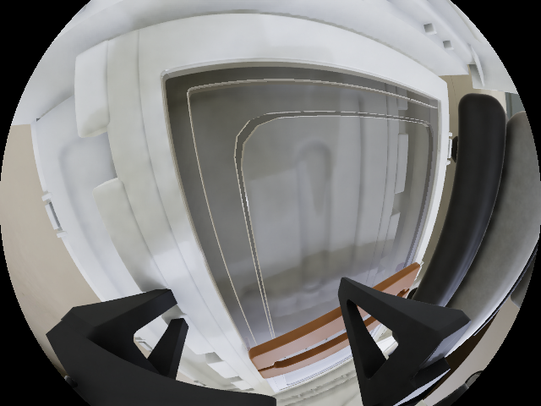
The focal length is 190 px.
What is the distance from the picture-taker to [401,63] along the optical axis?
73mm

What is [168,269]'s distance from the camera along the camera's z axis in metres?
0.070

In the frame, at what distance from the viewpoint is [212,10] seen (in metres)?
0.045

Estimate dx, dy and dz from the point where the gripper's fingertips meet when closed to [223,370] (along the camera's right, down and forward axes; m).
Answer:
(-0.040, 0.099, 0.014)

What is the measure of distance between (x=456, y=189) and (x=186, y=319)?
0.976 ft

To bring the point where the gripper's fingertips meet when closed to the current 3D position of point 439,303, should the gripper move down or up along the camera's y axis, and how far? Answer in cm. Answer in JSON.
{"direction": "down", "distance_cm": 10.8}

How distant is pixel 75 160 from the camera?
0.221 feet

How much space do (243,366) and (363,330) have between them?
12.3cm

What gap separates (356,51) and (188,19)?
7.6 cm

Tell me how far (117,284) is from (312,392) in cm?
38.7

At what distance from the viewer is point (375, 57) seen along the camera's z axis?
0.221ft

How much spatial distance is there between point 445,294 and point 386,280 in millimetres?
176

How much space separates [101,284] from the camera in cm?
9.5

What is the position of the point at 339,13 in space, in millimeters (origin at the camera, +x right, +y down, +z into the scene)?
(33, -91, 53)

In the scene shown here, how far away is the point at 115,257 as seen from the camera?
9.6cm

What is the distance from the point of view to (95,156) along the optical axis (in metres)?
0.072

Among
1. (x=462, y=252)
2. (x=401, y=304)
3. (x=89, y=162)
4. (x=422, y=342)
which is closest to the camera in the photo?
(x=422, y=342)

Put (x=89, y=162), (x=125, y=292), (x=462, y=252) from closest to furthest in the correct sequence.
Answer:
(x=89, y=162) < (x=125, y=292) < (x=462, y=252)

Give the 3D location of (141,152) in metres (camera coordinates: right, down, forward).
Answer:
(-0.045, -0.017, 0.052)

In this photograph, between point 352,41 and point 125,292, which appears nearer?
point 352,41

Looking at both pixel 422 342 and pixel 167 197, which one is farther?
pixel 167 197

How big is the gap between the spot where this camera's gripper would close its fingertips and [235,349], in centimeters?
6.6

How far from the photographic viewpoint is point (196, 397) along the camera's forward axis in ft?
0.067

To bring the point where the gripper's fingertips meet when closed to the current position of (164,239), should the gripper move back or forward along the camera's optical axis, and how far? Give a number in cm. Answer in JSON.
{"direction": "back", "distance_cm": 3.8}

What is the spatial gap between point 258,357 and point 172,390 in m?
0.115

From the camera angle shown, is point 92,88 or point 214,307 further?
point 214,307

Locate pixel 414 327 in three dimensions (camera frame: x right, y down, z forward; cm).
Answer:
(4.6, 3.9, 3.7)
